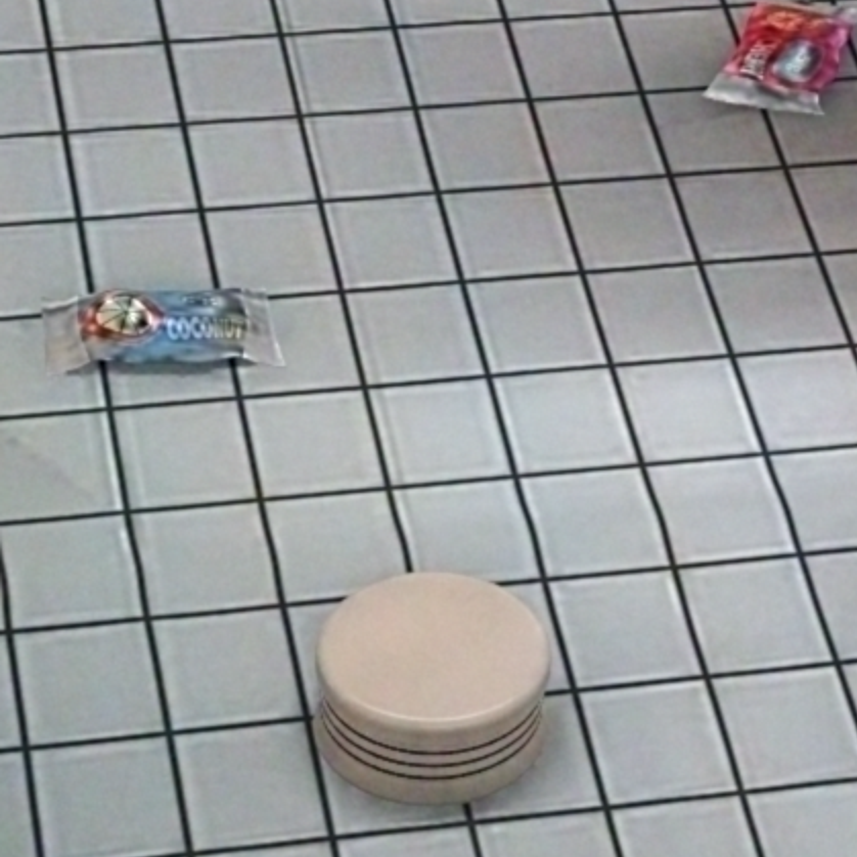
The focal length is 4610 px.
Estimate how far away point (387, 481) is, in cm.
136.9
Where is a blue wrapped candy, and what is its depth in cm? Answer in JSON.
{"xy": [117, 322], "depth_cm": 140.5}
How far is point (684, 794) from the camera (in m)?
1.275
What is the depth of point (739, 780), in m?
1.282
